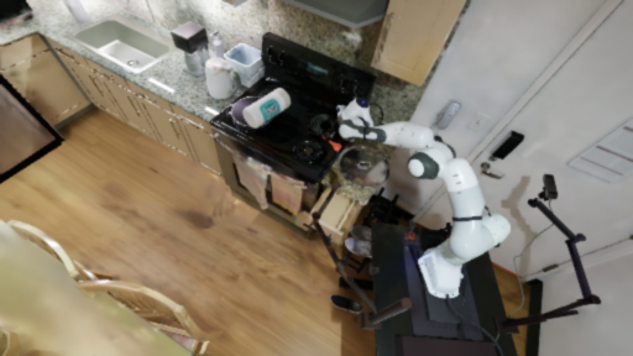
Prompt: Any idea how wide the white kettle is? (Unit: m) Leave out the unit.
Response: 0.20

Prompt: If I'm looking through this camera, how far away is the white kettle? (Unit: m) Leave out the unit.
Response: 1.70

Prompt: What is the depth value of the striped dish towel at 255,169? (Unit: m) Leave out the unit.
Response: 1.58

